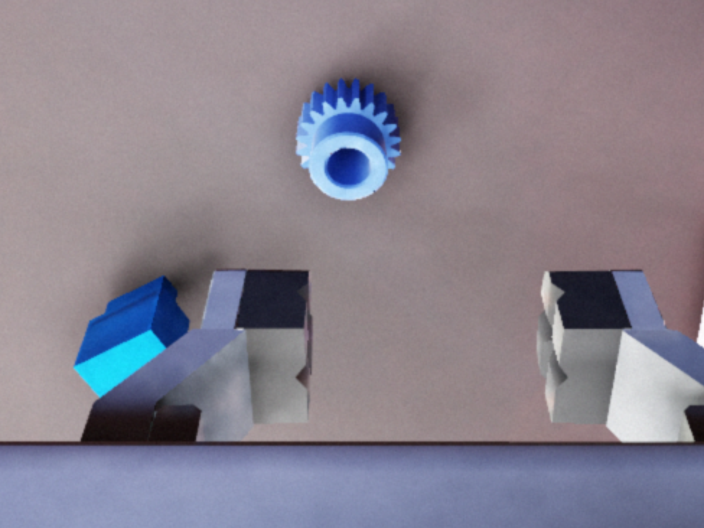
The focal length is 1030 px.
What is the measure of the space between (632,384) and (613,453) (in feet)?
0.116

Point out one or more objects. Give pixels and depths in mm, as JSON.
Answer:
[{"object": "small blue toothed cylinder", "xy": [352, 140], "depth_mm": 204}]

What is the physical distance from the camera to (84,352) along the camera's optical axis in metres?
0.232

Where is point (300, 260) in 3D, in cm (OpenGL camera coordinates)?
(-1.2, 0.1, -24.4)

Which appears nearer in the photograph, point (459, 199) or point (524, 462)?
point (524, 462)

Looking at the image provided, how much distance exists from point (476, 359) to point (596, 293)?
0.372 feet

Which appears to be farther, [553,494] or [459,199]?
[459,199]

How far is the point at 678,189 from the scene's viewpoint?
9.21 inches

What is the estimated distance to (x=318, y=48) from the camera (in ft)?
0.707

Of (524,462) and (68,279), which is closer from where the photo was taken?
(524,462)

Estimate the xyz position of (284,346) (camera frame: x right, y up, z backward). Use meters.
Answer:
(-0.009, -0.012, -0.145)

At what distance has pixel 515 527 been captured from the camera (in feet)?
0.332

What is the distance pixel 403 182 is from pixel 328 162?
27mm

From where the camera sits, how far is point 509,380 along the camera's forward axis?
10.42 inches

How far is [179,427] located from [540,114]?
0.420ft

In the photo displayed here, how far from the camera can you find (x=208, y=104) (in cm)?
22.2

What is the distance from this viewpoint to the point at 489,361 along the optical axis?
0.261 m

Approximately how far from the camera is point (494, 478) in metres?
0.106
